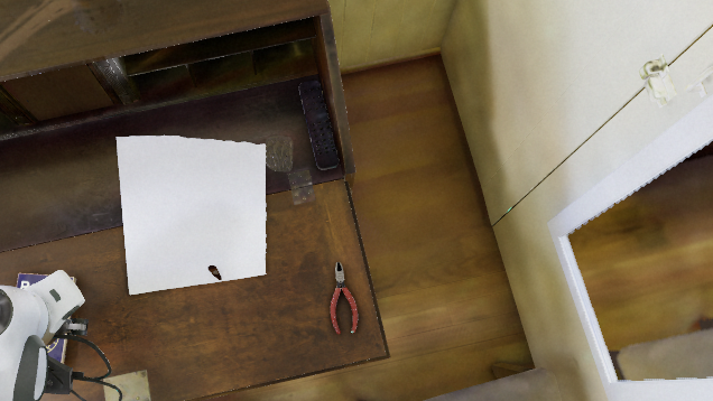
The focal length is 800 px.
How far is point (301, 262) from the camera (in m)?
1.48
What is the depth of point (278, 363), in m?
1.43
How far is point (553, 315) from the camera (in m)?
1.90
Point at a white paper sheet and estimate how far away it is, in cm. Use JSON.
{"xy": [168, 225], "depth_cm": 150.6}
